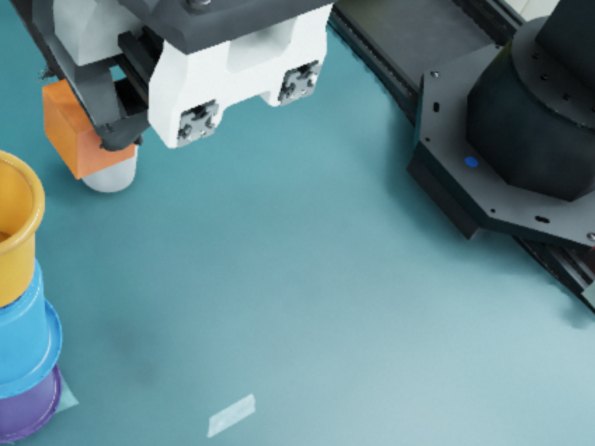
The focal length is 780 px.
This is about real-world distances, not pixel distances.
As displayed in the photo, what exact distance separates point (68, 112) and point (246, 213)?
357mm

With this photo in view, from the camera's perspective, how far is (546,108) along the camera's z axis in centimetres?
59.1

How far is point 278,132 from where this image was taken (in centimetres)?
67.6

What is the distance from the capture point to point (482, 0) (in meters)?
0.82

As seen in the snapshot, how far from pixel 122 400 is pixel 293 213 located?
211 millimetres

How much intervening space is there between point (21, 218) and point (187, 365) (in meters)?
0.20

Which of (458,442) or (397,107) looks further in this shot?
(397,107)

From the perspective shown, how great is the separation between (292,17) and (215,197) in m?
0.45

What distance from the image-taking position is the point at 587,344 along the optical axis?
61.5cm

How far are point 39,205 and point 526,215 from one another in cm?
41.2

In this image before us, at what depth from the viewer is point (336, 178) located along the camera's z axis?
0.66m

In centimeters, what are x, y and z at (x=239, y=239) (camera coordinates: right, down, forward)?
(-4.5, 1.3, 60.0)

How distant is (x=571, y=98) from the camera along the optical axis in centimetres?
59.9

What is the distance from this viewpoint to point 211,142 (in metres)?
0.65

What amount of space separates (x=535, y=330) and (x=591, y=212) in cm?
10.7

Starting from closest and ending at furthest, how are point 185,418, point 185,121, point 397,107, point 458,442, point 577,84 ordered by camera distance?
point 185,121 → point 185,418 → point 458,442 → point 577,84 → point 397,107

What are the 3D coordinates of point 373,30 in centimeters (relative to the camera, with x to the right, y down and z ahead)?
(7.2, -18.6, 78.7)

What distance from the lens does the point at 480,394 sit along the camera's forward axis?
0.57 metres

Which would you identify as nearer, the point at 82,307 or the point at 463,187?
the point at 82,307

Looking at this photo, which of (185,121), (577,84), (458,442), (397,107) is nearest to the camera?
(185,121)

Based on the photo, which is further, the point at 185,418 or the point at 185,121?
the point at 185,418

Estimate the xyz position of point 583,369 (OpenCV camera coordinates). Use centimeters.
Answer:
(21.1, 11.0, 60.3)

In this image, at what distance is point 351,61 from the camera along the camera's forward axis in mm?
735
